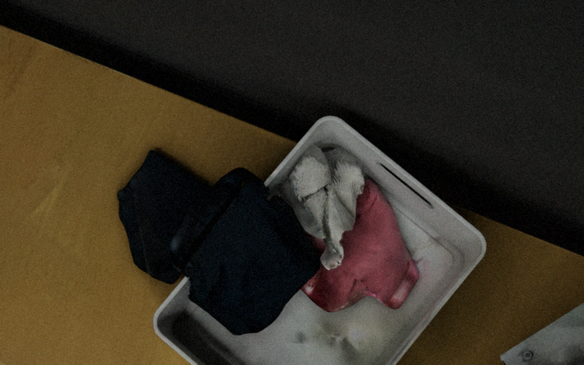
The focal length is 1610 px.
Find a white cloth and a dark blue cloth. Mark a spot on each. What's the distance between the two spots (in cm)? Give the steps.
White cloth: at (311, 197), depth ≈ 221.5 cm
Dark blue cloth: at (263, 240), depth ≈ 214.8 cm
Gap across the image ≈ 8.7 cm
Depth gap = 221.5 − 214.8 = 6.7 cm
Distance = √(gap across the image² + depth gap²) = √(8.7² + 6.7²) = 11.0 cm
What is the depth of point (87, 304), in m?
2.30
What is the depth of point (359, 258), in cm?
226.3
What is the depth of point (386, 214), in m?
2.30
